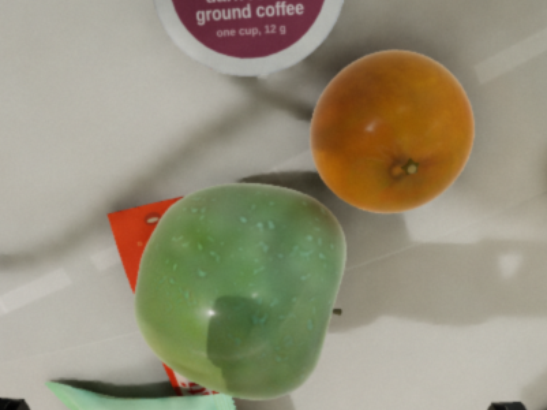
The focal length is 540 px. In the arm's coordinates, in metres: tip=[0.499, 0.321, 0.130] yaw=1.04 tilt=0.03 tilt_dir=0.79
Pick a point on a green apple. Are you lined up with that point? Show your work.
Green apple: pixel (221, 330)
Where the gripper would land: (259, 290)
Error right in the picture ≈ -0.011 m
Error up in the picture ≈ -0.011 m
Picture right, in the arm's axes = (cos(yaw), sin(yaw)) = (cos(1.04), sin(1.04)) = (0.506, 0.862)
Picture up, in the arm's axes = (-sin(yaw), cos(yaw)) = (-0.862, 0.506)
Move = error right × picture right + error up × picture up = -0.011 × (0.506, 0.862) + (-0.011) × (-0.862, 0.506) = (0.004, -0.015) m
Goal = tip + move = (0.499, 0.321) + (0.004, -0.015) = (0.503, 0.306) m
Length of the move = √(0.004² + (-0.015)²) = 0.016 m
Lined up (within 0.02 m)? 0.016 < 0.02, so yes
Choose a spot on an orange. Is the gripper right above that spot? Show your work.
Orange: pixel (397, 142)
Where the gripper would land: (259, 290)
Error right in the picture ≈ 0.038 m
Error up in the picture ≈ 0.035 m
Picture right, in the arm's axes = (cos(yaw), sin(yaw)) = (cos(1.04), sin(1.04)) = (0.506, 0.862)
Picture up, in the arm's axes = (-sin(yaw), cos(yaw)) = (-0.862, 0.506)
Move = error right × picture right + error up × picture up = 0.038 × (0.506, 0.862) + 0.035 × (-0.862, 0.506) = (-0.011, 0.050) m
Goal = tip + move = (0.499, 0.321) + (-0.011, 0.050) = (0.488, 0.371) m
Length of the move = √((-0.011)² + 0.050²) = 0.051 m
Lined up (within 0.02 m)? 0.051 ≥ 0.02, so no
